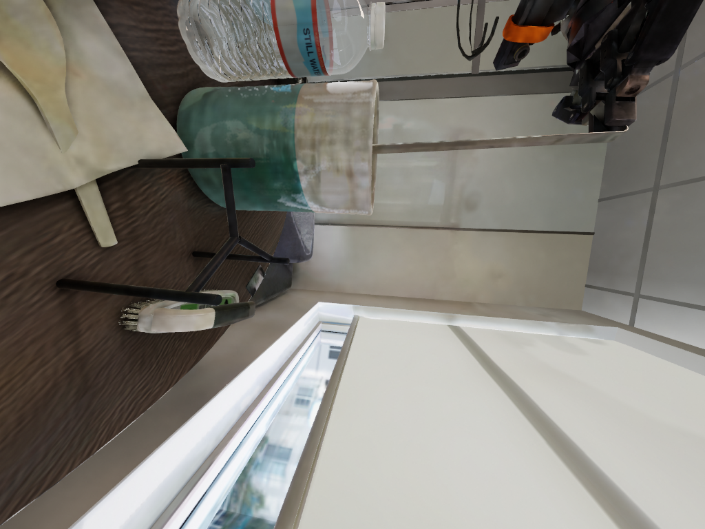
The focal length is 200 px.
Operator: Report the depth value at the scrub brush @ (177, 316). Answer in cm. Round it. Say it as you would aloud.
Robot: sixteen centimetres
Operator: Report the depth value at the metal ladle @ (376, 147). Answer in cm. Round it. Say it as you would aloud.
Robot: twenty-four centimetres
Operator: Report the depth value at point (254, 273). Answer in cm. Round it. Say it as you would aloud.
Robot: thirty-four centimetres
Operator: Report the depth value at the black stand @ (169, 295). Answer in cm. Round it. Say it as you would aloud.
Robot: twelve centimetres
Operator: Report the depth value at point (466, 253). Answer in cm. Round it. Say it as you would aloud.
Robot: one hundred fifty-nine centimetres
Operator: Report the depth value at point (560, 279). Answer in cm. Round it. Say it as you would aloud.
Robot: one hundred fifty-two centimetres
Operator: does point (43, 207) exceed 9 centimetres in distance from the camera
Reply YES or NO.
Robot: YES
